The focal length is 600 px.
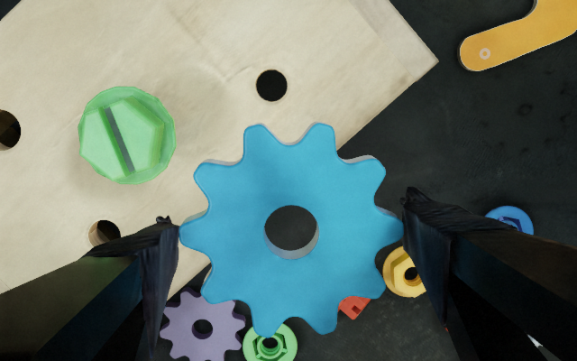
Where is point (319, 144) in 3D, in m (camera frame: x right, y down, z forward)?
(0.007, -0.008, 0.140)

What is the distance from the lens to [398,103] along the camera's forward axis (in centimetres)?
36.7

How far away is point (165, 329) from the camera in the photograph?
0.375 m

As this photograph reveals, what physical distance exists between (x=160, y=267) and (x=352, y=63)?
0.448ft

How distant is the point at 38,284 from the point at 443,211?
0.280ft

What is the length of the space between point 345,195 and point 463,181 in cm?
25.2

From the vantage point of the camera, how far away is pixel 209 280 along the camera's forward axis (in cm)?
14.4

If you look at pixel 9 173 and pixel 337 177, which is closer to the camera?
pixel 337 177

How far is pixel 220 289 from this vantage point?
0.145 meters

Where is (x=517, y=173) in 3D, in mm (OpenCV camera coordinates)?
(144, -4, 375)

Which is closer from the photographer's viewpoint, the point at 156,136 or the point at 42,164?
the point at 156,136

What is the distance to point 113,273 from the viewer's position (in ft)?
0.356

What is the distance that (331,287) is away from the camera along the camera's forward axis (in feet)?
0.476

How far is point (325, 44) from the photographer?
0.773ft

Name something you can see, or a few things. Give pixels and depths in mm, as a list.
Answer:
- purple gear (210,343): 377 mm

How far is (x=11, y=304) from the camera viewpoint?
93 mm

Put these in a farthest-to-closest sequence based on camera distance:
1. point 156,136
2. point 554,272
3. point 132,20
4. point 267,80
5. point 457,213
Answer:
1. point 267,80
2. point 132,20
3. point 156,136
4. point 457,213
5. point 554,272
